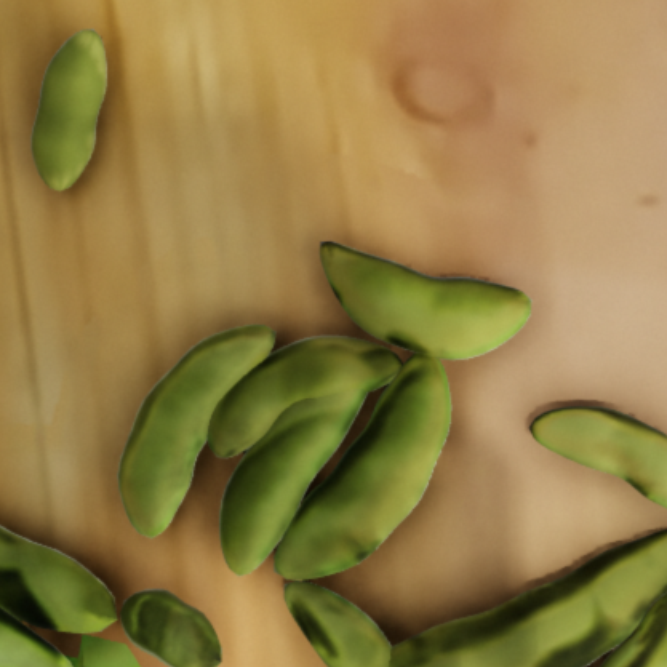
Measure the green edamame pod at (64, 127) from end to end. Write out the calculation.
Real span: about 3.3 cm
Edge pixels: (52, 188), (85, 29)
Span in pixels = sqrt((85 - 52)^2 + (188 - 29)^2) = 162 px
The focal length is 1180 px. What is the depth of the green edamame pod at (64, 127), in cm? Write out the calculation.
Distance from the camera = focal length * real span / span in pixels = 1180 * 3.3 / 162 = 24.0 cm
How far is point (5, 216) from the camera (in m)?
0.242
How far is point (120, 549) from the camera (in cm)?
23.4
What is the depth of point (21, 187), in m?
0.242
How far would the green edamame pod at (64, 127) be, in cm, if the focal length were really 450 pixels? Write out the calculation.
Distance from the camera = focal length * real span / span in pixels = 450 * 3.3 / 162 = 9.2 cm
